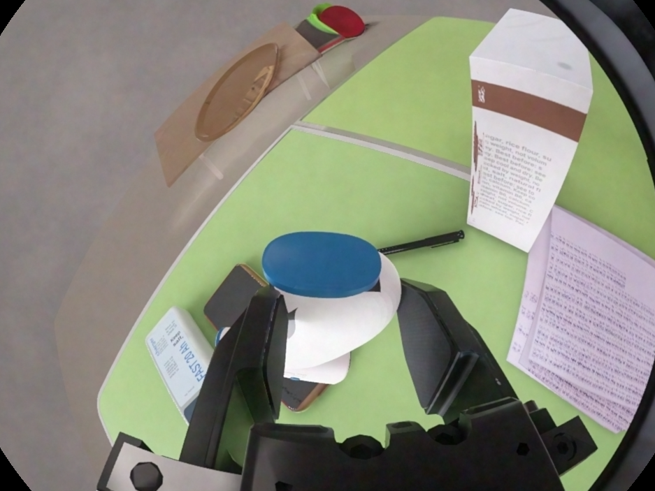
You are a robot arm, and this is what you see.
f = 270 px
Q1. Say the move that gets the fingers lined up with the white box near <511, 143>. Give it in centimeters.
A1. right 11.0 cm, then up 6.1 cm

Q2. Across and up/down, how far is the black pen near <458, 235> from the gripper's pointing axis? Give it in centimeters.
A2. right 11.8 cm, then down 3.0 cm

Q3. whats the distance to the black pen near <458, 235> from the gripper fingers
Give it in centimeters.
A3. roughly 17.1 cm

